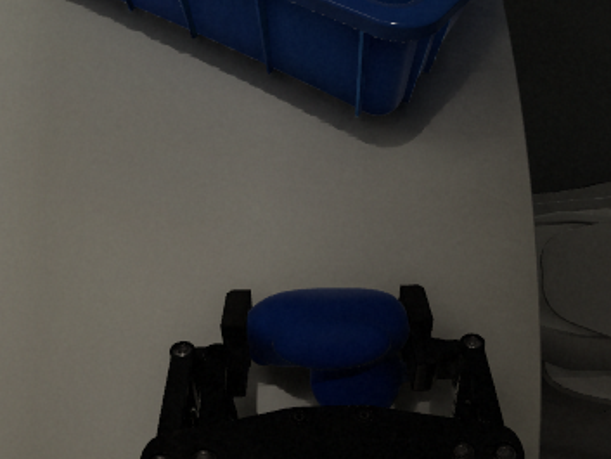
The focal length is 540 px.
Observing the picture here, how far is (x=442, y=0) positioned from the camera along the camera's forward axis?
17.7 centimetres

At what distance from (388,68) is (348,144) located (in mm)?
41

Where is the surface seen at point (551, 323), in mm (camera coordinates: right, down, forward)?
(322, 126, 657)

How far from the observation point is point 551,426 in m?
0.76

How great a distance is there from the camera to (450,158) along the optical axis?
0.765ft

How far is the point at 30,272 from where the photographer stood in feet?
0.69

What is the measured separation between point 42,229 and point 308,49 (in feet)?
0.46

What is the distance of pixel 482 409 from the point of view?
0.13 m

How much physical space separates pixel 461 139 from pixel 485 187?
0.086 ft

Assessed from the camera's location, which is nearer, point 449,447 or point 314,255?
point 449,447

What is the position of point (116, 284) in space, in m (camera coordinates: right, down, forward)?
(-0.076, 0.023, 0.209)

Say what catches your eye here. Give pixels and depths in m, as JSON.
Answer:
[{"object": "blue toy", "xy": [343, 361], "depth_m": 0.147}]

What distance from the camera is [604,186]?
0.99m

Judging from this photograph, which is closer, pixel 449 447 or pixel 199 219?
pixel 449 447

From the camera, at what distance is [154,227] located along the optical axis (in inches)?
8.67

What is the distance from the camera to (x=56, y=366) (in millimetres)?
195

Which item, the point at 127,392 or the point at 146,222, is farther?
the point at 146,222

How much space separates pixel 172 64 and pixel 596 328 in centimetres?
63.6
